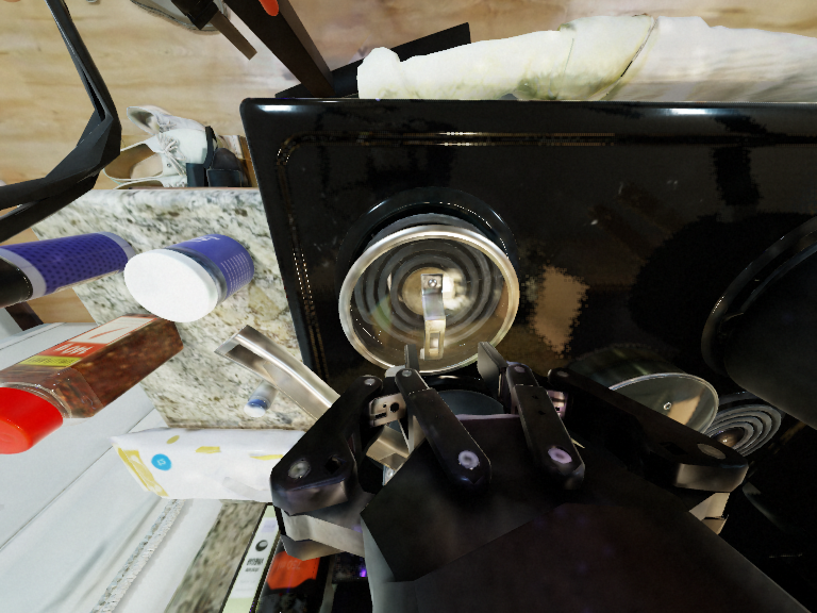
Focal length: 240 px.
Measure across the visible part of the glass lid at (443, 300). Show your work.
Real span: about 17.1 cm
Endpoints: (339, 300), (518, 300)
Span in the image = 518 - 339 = 179 px
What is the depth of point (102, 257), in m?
0.238
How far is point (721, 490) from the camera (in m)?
0.067
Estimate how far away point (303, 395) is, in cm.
14.9
